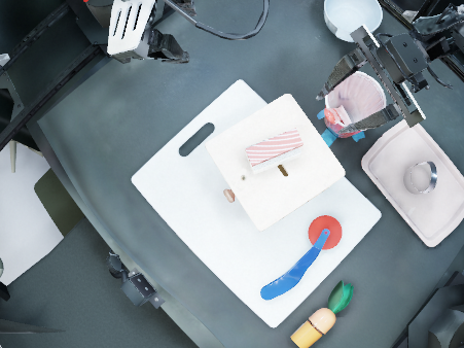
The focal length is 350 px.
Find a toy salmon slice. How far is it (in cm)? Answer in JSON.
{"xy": [269, 145], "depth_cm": 45.9}
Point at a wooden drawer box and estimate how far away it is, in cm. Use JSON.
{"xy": [307, 173], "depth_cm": 48.5}
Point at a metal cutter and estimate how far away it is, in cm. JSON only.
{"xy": [432, 170], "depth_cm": 53.6}
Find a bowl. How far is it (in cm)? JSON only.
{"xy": [340, 16], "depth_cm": 69.5}
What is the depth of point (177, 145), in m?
0.597
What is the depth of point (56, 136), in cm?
59.3
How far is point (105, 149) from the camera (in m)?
0.592
